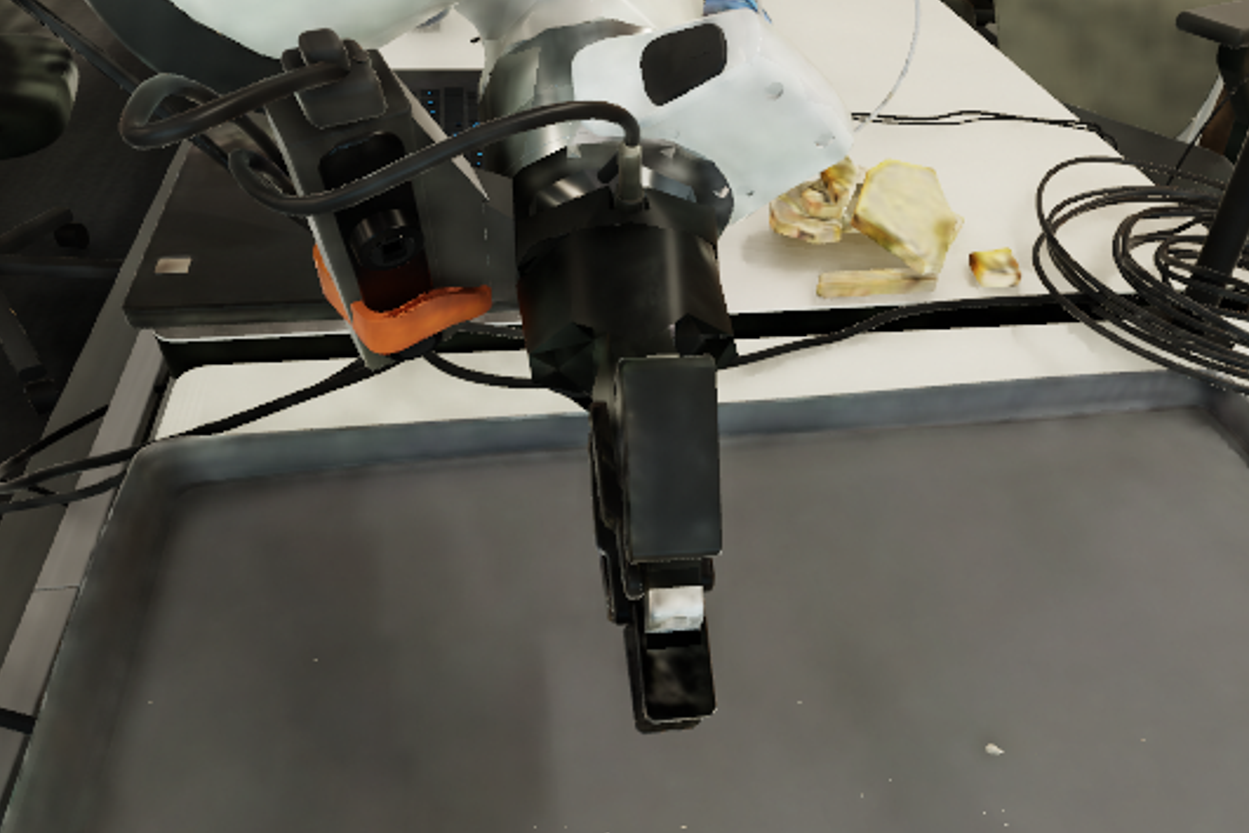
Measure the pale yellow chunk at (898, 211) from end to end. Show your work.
True size ≈ 6.8 cm
Edges: (858, 198), (952, 229)
Apparent size = sqrt((952 - 858)^2 + (229 - 198)^2) = 99 px
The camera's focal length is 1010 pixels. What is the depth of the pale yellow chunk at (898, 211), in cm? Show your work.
Distance from the camera = focal length * true size / apparent size = 1010 * 6.8 / 99 = 69.4 cm
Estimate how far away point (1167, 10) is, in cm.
148.5
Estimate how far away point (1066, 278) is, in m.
0.726
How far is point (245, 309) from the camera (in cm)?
58.9
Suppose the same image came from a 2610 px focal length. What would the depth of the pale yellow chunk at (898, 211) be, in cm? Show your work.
Distance from the camera = focal length * true size / apparent size = 2610 * 6.8 / 99 = 179.3 cm
